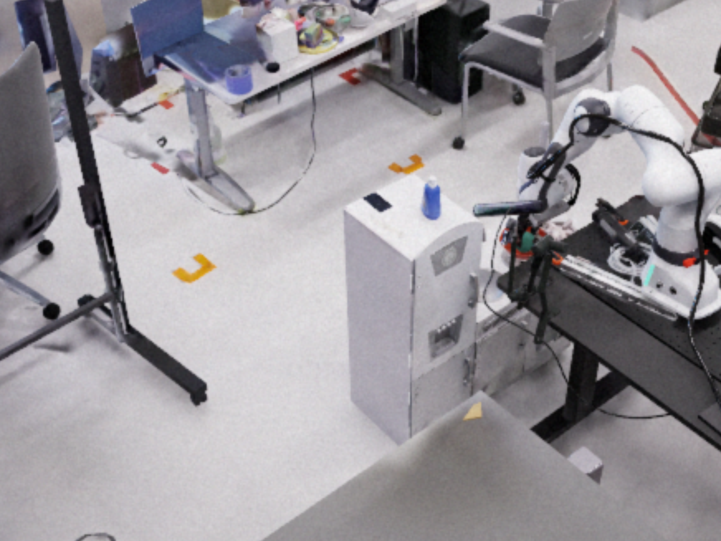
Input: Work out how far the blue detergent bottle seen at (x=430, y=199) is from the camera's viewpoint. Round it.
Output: 3.0m
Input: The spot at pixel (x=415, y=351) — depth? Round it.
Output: 3.1m
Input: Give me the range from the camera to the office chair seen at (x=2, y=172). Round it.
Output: 3.3m
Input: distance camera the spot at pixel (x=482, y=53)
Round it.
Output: 4.4m
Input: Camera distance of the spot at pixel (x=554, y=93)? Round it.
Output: 4.2m
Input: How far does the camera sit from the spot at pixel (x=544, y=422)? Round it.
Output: 3.4m
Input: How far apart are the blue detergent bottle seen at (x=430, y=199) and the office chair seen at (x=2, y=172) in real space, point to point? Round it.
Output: 1.3m
